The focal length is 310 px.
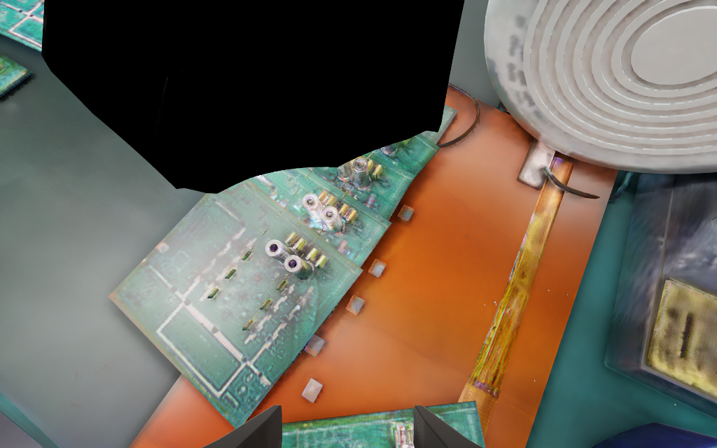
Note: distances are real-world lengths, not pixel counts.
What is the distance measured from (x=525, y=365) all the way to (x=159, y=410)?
0.769 ft

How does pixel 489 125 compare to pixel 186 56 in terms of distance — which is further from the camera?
pixel 489 125

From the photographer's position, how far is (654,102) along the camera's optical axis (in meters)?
0.18

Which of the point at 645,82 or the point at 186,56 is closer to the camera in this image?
the point at 186,56

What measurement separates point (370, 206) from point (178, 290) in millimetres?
145

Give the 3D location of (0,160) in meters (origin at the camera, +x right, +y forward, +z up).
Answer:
(-0.301, 0.261, 0.053)

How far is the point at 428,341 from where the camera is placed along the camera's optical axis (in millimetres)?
209

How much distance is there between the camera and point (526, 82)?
0.21 meters

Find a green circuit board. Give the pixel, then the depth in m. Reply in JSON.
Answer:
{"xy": [186, 310], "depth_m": 0.208}

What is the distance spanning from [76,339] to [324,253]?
0.588 feet

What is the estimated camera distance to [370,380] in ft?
0.66

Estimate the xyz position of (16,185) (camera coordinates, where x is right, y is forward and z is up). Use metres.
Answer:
(-0.278, 0.253, 0.032)

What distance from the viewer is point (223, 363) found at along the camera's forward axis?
0.20 m

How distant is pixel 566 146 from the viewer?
234 millimetres

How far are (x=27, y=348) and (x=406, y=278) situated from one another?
0.860 feet

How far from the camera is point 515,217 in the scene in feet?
0.79

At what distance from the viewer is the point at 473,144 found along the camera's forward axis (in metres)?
0.27
